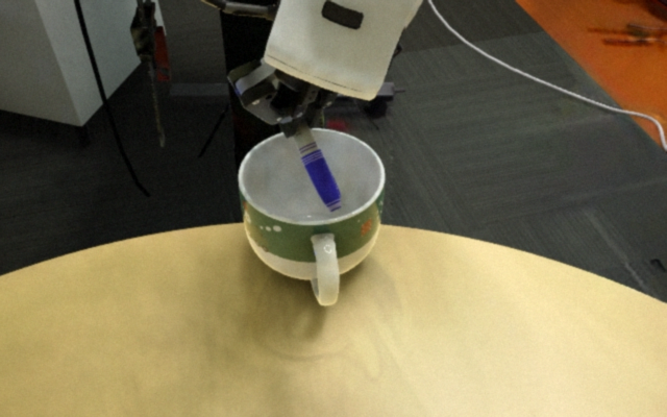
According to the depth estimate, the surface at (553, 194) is 1.8 m from the camera.
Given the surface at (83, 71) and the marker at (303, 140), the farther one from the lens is the surface at (83, 71).
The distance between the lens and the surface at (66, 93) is 1.7 m.
